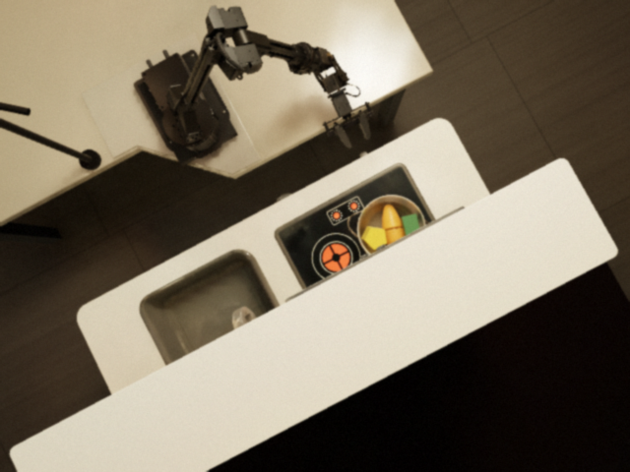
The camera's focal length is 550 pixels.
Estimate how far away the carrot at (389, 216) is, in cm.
103.4
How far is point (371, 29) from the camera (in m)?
1.176
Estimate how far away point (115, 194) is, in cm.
162.3
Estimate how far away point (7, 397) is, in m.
1.608
